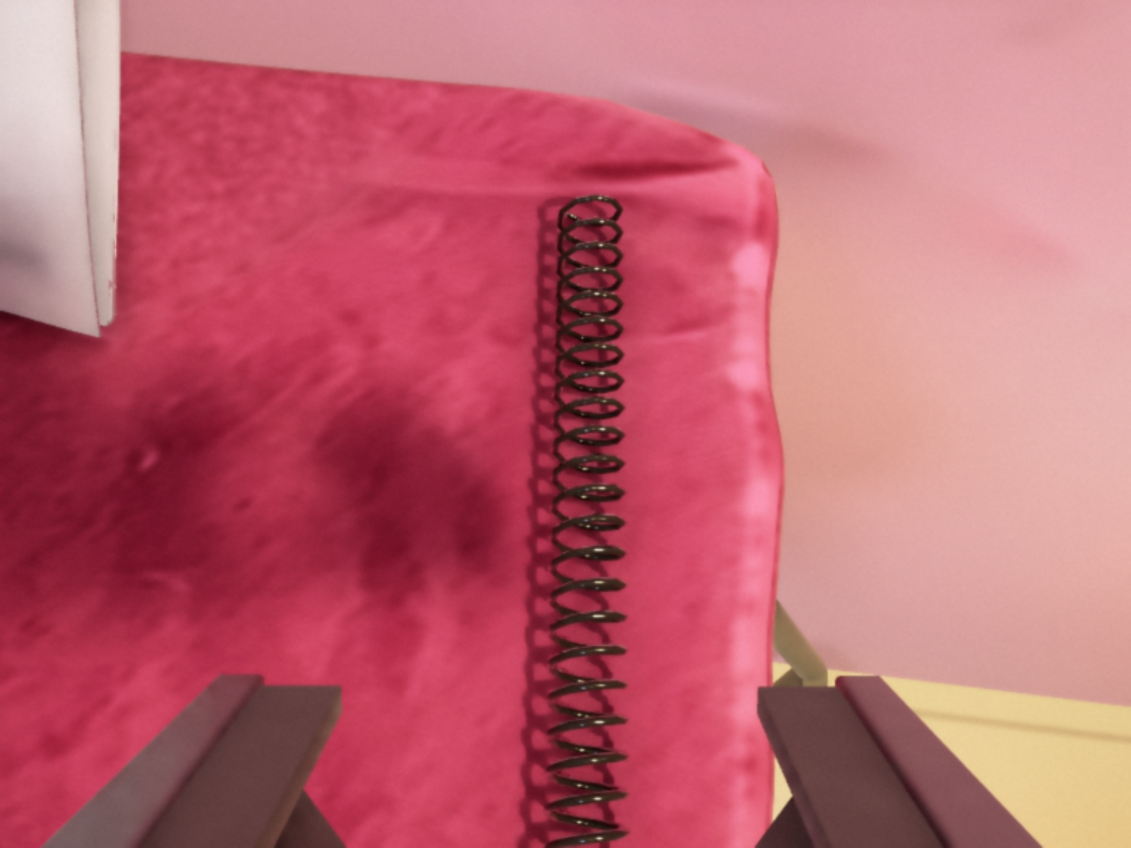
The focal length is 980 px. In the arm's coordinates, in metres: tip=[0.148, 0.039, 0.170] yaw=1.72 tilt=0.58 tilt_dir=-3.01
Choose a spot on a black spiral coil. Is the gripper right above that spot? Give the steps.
Black spiral coil: at (616, 755)
Spot straight below the gripper: (550, 815)
Error right in the image ≈ 0.011 m
Error up in the image ≈ 0.010 m
Image right, in the arm's axes = (cos(yaw), sin(yaw)) = (cos(1.72), sin(1.72)) = (-0.149, 0.989)
Image up, in the arm's axes = (-sin(yaw), cos(yaw)) = (-0.989, -0.149)
Move = error right * image right + error up * image up = 0.011 * (-0.149, 0.989) + 0.010 * (-0.989, -0.149) = (-0.012, 0.009) m
Goal = tip + move = (0.148, 0.039) + (-0.012, 0.009) = (0.136, 0.048) m
Distance to move = sqrt((-0.012)^2 + 0.009^2) = 0.015 m
Lined up (within 0.02 m)? 0.015 < 0.02, so yes
